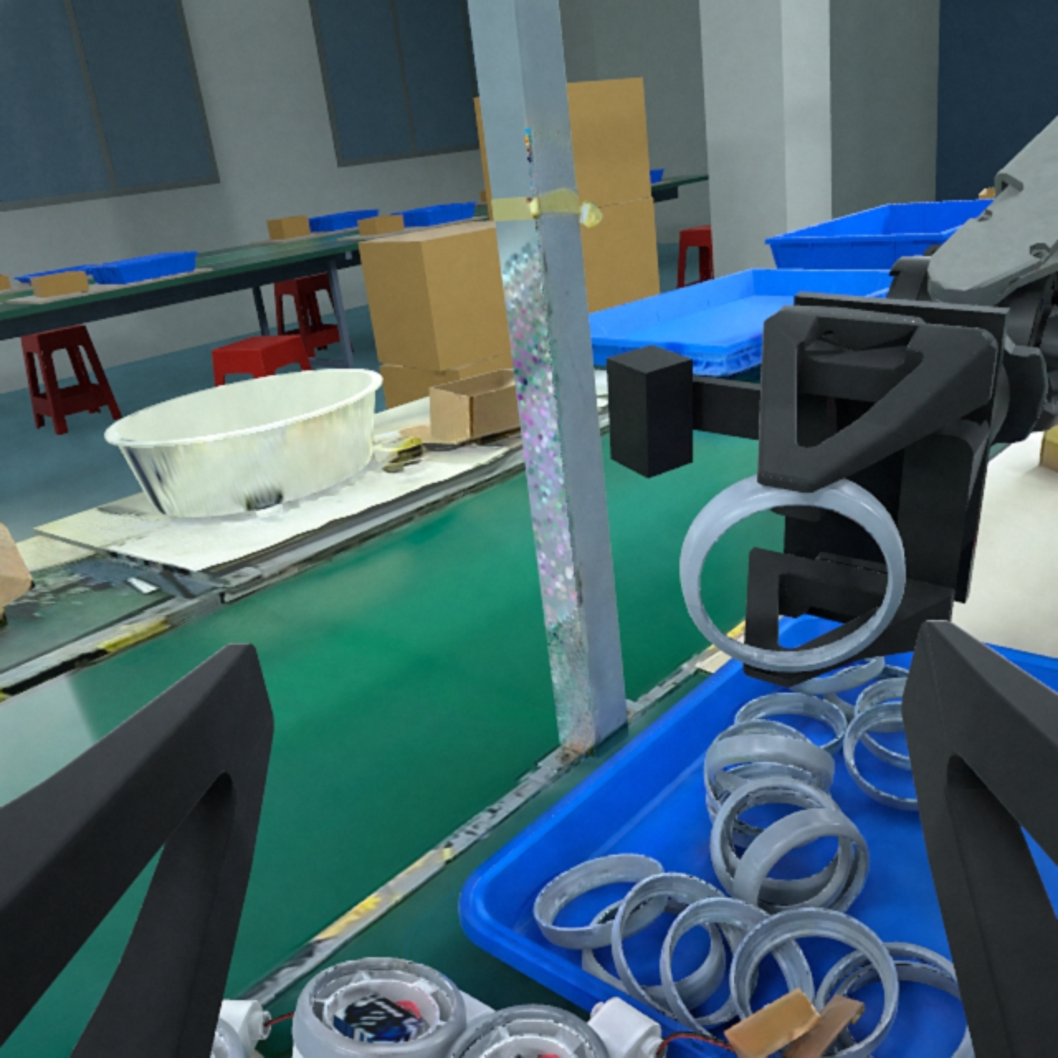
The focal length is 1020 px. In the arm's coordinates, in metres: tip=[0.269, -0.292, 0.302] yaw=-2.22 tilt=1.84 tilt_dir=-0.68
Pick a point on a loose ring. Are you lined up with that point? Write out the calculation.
Loose ring: pixel (695, 913)
Going straight down, the gripper lands: below the image
Gap right in the image ~ 0.023 m
Gap up in the image ~ 0.221 m
Image right, in the arm's axes = (cos(yaw), sin(yaw)) = (cos(-2.22), sin(-2.22)) = (-0.605, -0.797)
Image up, in the arm's axes = (-sin(yaw), cos(yaw)) = (0.797, -0.605)
Move = gap right * image right + gap up * image up = 0.023 * (-0.605, -0.797) + 0.221 * (0.797, -0.605) = (0.162, -0.152) m
Goal = tip + move = (0.269, -0.292) + (0.162, -0.152) = (0.431, -0.444) m
Length of the move = sqrt(0.162**2 + (-0.152)**2) = 0.222 m
Lined up (within 0.02 m)? 0.222 >= 0.02, so no
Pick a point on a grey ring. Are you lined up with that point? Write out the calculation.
Grey ring: pixel (723, 509)
Going straight down, the gripper lands: below the image
Gap right in the image ~ 0.034 m
Gap up in the image ~ 0.147 m
Image right, in the arm's axes = (cos(yaw), sin(yaw)) = (cos(-2.22), sin(-2.22)) = (-0.605, -0.797)
Image up, in the arm's axes = (-sin(yaw), cos(yaw)) = (0.797, -0.605)
Move = gap right * image right + gap up * image up = 0.034 * (-0.605, -0.797) + 0.147 * (0.797, -0.605) = (0.097, -0.116) m
Goal = tip + move = (0.269, -0.292) + (0.097, -0.116) = (0.366, -0.408) m
Length of the move = sqrt(0.097**2 + (-0.116)**2) = 0.151 m
Lined up (within 0.02 m)? 0.151 >= 0.02, so no
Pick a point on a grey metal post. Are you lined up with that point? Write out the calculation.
Grey metal post: pixel (584, 652)
Going straight down, the gripper lands: below the image
Gap right in the image ~ -0.016 m
Gap up in the image ~ 0.382 m
Image right, in the arm's axes = (cos(yaw), sin(yaw)) = (cos(-2.22), sin(-2.22)) = (-0.605, -0.797)
Image up, in the arm's axes = (-sin(yaw), cos(yaw)) = (0.797, -0.605)
Move = gap right * image right + gap up * image up = -0.016 * (-0.605, -0.797) + 0.382 * (0.797, -0.605) = (0.314, -0.218) m
Goal = tip + move = (0.269, -0.292) + (0.314, -0.218) = (0.583, -0.510) m
Length of the move = sqrt(0.314**2 + (-0.218)**2) = 0.382 m
Lined up (within 0.02 m)? 0.382 >= 0.02, so no
